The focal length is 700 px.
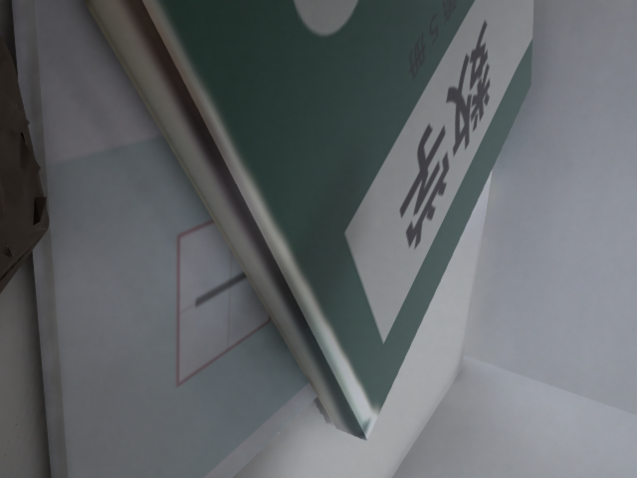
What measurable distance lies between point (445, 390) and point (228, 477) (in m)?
0.25

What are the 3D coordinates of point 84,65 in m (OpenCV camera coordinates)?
(-0.037, -0.028, 0.113)

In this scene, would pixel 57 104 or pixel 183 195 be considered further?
pixel 183 195

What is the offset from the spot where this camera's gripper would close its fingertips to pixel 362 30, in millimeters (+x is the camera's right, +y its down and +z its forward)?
(5, -38, 83)

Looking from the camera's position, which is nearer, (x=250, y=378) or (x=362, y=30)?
(x=362, y=30)

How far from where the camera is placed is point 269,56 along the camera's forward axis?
5.32 inches

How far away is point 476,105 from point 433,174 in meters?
0.04

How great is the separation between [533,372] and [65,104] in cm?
38.0

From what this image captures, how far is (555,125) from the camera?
364 mm

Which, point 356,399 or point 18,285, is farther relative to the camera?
point 356,399

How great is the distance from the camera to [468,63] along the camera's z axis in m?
0.24

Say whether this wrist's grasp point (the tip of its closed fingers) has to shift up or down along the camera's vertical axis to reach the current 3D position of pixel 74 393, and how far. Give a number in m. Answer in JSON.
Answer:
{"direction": "down", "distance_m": 0.040}

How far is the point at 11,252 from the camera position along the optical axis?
7.9 centimetres

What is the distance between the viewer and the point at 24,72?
0.348 feet

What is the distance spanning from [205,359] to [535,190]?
267 mm

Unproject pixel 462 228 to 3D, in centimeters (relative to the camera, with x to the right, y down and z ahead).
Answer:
(5.9, -0.4, 28.6)

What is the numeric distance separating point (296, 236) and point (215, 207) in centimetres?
2.3

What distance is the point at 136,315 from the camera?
0.14 meters

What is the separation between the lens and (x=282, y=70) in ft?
0.46

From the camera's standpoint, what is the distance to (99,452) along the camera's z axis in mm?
142

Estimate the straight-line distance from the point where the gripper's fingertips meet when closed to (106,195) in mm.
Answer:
60

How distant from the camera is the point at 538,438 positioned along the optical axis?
39.1 cm

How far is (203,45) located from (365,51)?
6.2 centimetres

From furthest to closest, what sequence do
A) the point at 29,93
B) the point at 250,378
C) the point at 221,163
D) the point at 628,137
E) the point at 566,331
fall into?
the point at 566,331 > the point at 628,137 > the point at 250,378 > the point at 221,163 > the point at 29,93

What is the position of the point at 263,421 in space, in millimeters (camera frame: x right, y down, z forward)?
(-16, 53, 203)

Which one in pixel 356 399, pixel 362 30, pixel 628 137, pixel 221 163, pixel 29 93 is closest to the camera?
pixel 29 93

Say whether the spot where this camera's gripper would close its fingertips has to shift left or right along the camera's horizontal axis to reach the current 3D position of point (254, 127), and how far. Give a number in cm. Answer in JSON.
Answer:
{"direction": "left", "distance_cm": 1.8}
